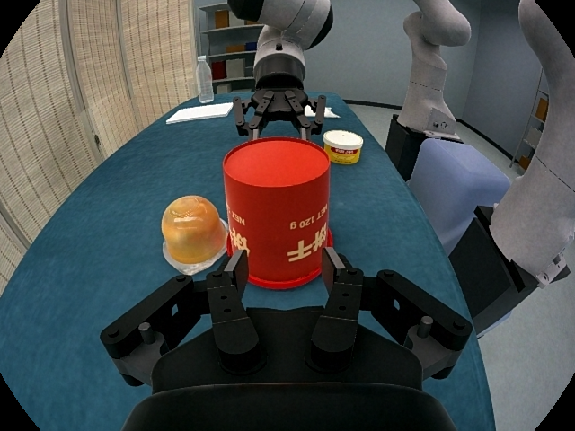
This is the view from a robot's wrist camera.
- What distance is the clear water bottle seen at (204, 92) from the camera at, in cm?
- 78.6 cm
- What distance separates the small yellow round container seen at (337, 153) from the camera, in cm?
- 39.1 cm
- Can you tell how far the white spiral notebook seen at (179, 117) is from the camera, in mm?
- 657 mm
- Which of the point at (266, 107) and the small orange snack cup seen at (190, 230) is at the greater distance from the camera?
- the point at (266, 107)
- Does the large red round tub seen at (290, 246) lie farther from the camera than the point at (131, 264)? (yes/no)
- no
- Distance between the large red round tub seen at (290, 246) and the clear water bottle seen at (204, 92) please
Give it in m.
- 0.871 m
